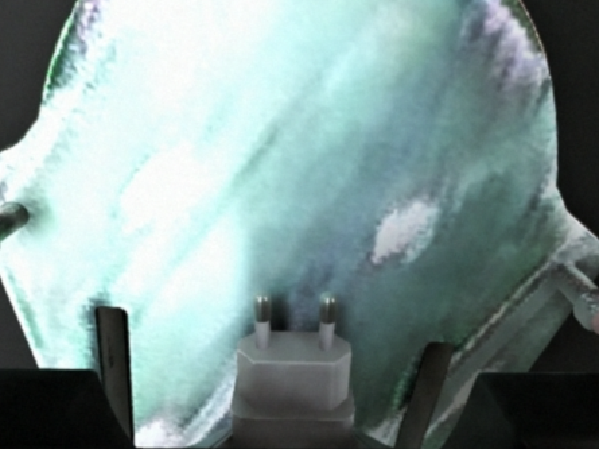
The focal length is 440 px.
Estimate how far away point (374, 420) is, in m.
0.160
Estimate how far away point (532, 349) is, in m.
0.145
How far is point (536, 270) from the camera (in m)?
0.132
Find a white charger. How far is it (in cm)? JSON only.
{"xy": [294, 403], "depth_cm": 13.1}
